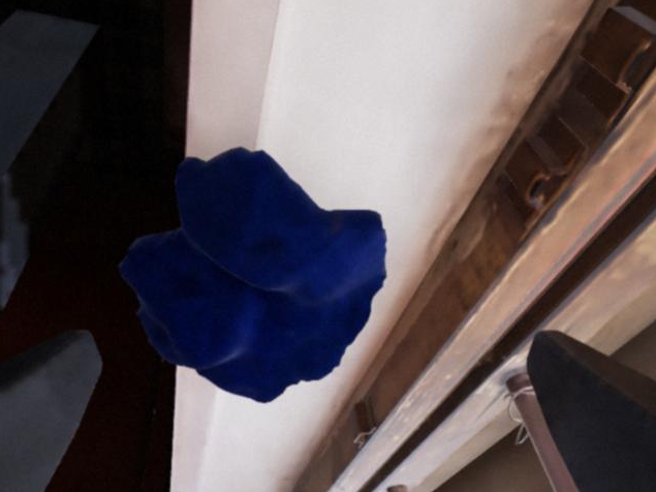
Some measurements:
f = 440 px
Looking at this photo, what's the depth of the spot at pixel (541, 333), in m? 0.085 m.
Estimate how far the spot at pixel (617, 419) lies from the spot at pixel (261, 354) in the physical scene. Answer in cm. 14.3 cm.
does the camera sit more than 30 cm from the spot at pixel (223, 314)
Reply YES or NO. NO.
